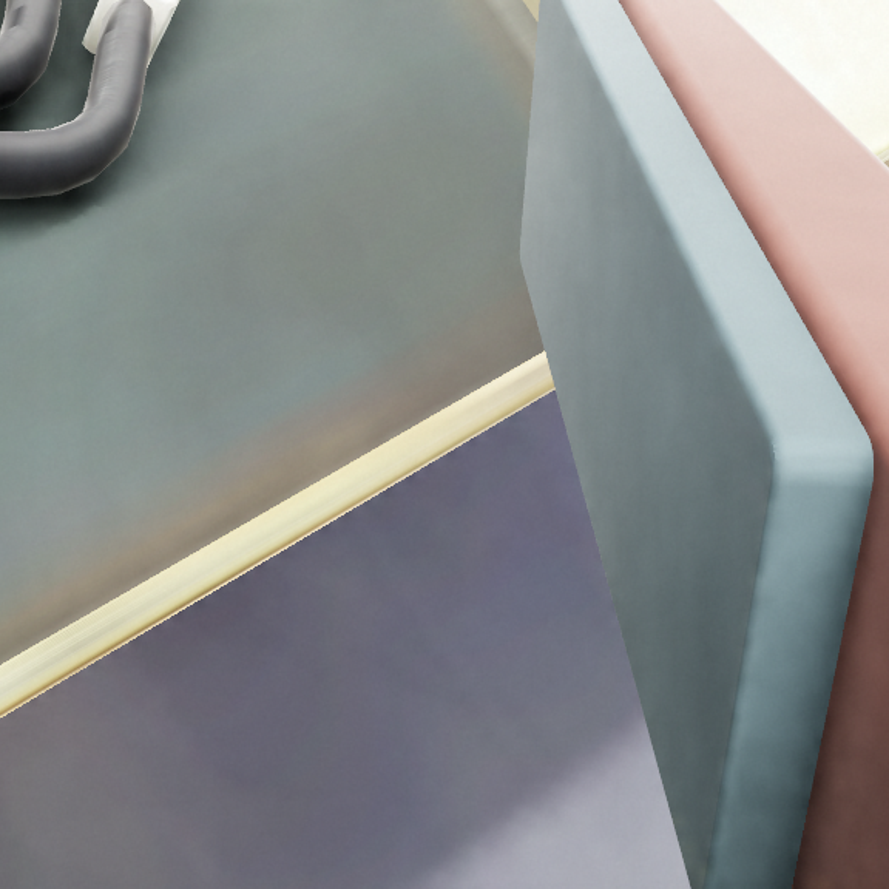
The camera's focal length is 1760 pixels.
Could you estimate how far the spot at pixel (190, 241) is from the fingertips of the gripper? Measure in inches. It's 1.9 in.
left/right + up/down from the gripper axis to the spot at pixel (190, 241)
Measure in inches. Aligning the claw with the spot at pixel (190, 241) in gripper coordinates takes 0.3 in left and 1.0 in down.
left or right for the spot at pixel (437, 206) Right, I think.
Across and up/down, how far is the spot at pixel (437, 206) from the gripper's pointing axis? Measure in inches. It's 0.6 in right and 1.0 in down.
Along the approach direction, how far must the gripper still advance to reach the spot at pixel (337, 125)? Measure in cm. 5.4 cm from the fingertips.
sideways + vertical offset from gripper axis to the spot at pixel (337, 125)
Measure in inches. The gripper should go 0.2 in right and 0.8 in down.
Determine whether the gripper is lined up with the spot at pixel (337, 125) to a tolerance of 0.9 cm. No
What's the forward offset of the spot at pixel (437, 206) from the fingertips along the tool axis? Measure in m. 0.051 m in the pointing direction.
